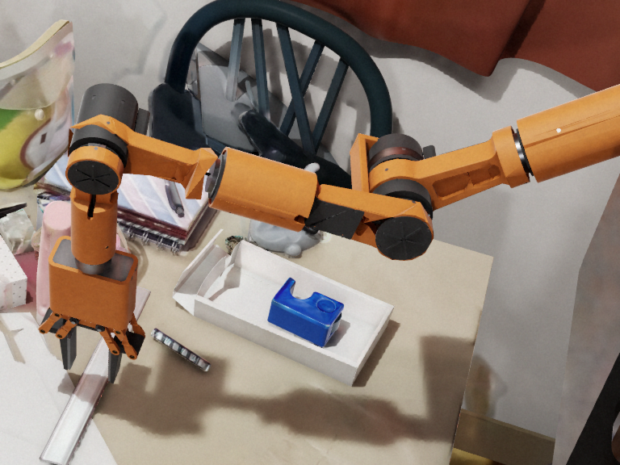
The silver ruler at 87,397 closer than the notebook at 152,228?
yes
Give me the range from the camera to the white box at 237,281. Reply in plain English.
From the look of it, the white box at 237,281 is 162 centimeters from the camera.
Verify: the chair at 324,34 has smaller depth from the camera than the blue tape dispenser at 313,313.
no
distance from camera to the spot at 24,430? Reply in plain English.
The photo places the spot at 24,430 at a depth of 137 centimeters.
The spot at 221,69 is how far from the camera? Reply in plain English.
From the viewpoint of this photo, the spot at 221,69 is 209 centimeters away.
